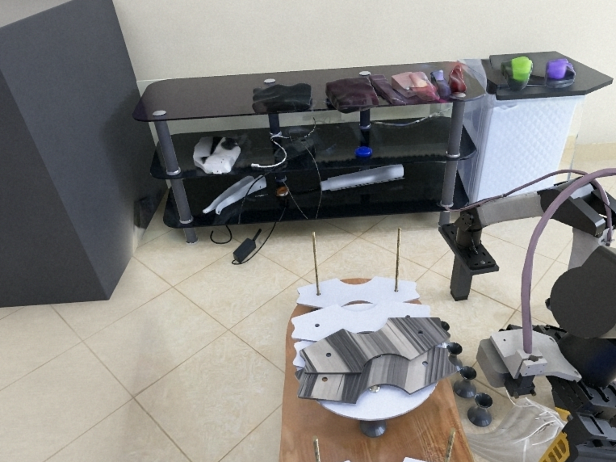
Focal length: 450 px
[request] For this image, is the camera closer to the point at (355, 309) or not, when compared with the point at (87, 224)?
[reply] yes
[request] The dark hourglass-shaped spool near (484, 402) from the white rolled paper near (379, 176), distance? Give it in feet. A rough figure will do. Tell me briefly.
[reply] Just about 3 feet.
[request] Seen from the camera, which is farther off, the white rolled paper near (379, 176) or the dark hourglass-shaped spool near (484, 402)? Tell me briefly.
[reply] The white rolled paper, it's more distant.
